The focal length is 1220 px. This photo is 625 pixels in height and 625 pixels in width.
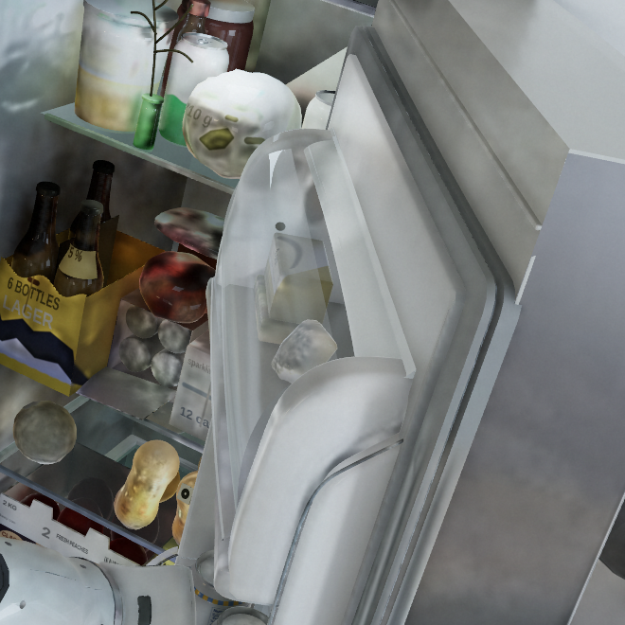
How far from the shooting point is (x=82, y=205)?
140.6cm

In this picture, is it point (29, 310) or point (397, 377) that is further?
point (29, 310)

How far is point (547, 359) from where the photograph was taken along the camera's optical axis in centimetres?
61.5

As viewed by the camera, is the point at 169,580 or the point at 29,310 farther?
the point at 29,310

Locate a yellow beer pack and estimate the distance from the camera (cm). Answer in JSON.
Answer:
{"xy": [77, 351], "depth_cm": 145.7}

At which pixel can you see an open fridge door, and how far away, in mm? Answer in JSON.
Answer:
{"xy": [383, 533], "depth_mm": 689}

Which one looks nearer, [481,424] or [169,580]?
[481,424]

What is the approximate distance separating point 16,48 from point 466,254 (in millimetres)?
828

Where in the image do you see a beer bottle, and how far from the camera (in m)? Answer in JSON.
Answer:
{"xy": [84, 278], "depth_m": 1.429}

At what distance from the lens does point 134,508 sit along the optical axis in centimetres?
153.0

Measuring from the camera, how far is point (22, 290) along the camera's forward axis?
4.780ft

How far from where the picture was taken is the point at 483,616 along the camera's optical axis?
692 millimetres

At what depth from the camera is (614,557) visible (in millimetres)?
1459

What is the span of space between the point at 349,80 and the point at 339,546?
1.375 ft

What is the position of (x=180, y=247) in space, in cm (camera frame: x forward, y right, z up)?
(157.2, -17.1, 8.4)

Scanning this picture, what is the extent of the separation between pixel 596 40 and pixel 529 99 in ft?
0.69

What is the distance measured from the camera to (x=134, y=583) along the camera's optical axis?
899 mm

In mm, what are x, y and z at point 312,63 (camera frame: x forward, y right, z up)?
(1723, 1, 354)

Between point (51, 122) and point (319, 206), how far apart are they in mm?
544

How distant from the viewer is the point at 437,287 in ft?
2.16
